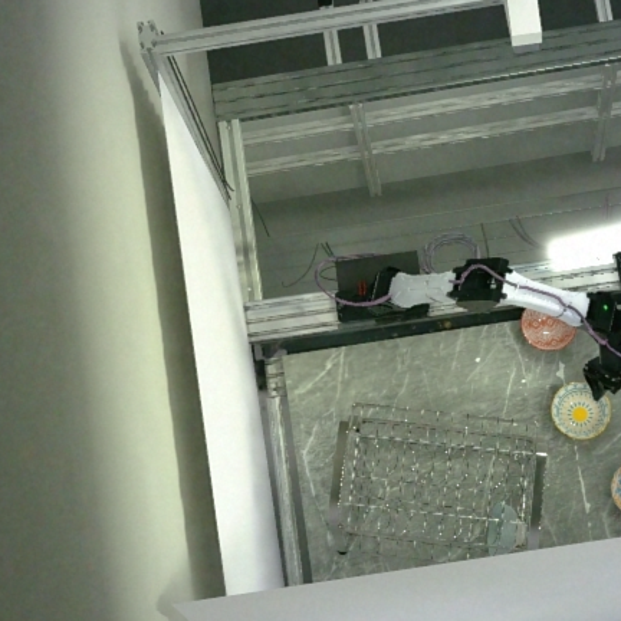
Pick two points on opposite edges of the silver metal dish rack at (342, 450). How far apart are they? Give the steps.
Physical span ≈ 40.0 cm
Opposite edges: (332, 476), (543, 496)
Span in pixels = √((543 - 332)² + (496 - 476)²) = 212 px
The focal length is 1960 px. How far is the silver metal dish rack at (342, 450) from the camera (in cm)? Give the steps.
Depth = focal length × physical span / span in pixels = 1960 × 40.0 / 212 = 369.8 cm
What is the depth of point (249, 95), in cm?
438.5
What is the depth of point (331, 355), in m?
4.22
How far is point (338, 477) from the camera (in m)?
3.73
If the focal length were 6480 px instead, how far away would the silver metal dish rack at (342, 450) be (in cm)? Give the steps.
Depth = focal length × physical span / span in pixels = 6480 × 40.0 / 212 = 1222.6 cm
